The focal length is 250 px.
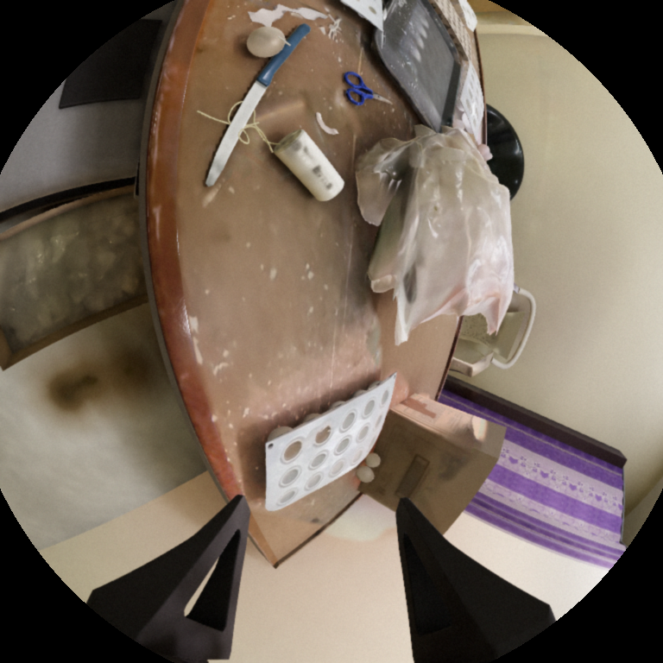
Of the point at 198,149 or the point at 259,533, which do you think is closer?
the point at 198,149

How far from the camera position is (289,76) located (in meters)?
0.157

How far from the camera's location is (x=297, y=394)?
0.331 meters

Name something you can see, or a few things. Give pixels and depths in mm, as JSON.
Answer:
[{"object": "blue scissors", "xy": [372, 96], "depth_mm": 229}, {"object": "white cylinder", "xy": [309, 166], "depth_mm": 190}, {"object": "black baking tray", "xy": [427, 68], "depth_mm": 284}, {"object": "cream ball", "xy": [274, 51], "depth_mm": 117}, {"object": "white cavity mold", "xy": [354, 425], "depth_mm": 400}]

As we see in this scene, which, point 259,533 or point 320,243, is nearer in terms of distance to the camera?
point 320,243

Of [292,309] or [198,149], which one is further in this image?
[292,309]

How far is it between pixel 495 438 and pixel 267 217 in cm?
67.9

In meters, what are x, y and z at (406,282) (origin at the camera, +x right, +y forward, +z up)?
(0.088, 0.284, 0.057)

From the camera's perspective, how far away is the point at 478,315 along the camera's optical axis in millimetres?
1572

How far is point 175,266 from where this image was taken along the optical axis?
0.168 metres

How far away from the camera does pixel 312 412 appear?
371mm

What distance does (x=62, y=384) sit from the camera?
37.0 cm

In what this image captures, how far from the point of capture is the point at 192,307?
0.191 meters

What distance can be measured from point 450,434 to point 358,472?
10.36 inches

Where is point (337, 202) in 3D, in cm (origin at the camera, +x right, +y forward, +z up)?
(0.7, 26.9, 15.0)

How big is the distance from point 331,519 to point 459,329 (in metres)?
0.833

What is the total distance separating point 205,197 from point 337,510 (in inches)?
33.44

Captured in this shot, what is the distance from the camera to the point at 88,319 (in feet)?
1.074
